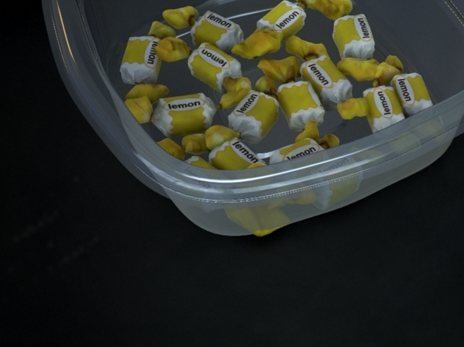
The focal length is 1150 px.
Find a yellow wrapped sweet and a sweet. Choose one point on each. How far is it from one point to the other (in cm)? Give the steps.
Yellow wrapped sweet: at (285, 23), depth ~ 51.5 cm
Sweet: at (136, 62), depth ~ 49.4 cm
Difference across the image ~ 6.6 cm
Depth difference = 51.5 - 49.4 = 2.1 cm
Straight-line distance = sqrt(difference across the image**2 + depth difference**2) = sqrt(6.6**2 + 2.1**2) = 6.9 cm
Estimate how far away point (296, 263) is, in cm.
44.4
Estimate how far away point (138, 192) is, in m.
0.47
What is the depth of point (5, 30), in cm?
52.7
